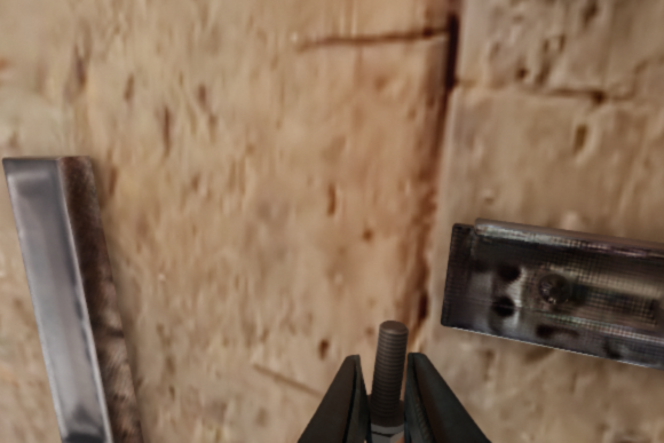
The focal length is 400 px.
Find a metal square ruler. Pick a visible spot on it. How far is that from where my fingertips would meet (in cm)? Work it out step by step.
Where the fingertips would meet: pixel (382, 378), depth ≈ 9.4 cm
Metal square ruler: pixel (78, 381), depth ≈ 14.8 cm
Forward = object depth − fingertip depth = 14.8 − 9.4 = 5.4 cm
Right of the fingertips ≈ -11.2 cm
Down from the fingertips ≈ 2.6 cm
Straight-line distance = √(forward² + right² + down²) = √(5.4² + (-11.2)² + 2.6²) = 12.7 cm
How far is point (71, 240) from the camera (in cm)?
13.5
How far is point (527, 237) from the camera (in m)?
0.101
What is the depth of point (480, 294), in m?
0.110
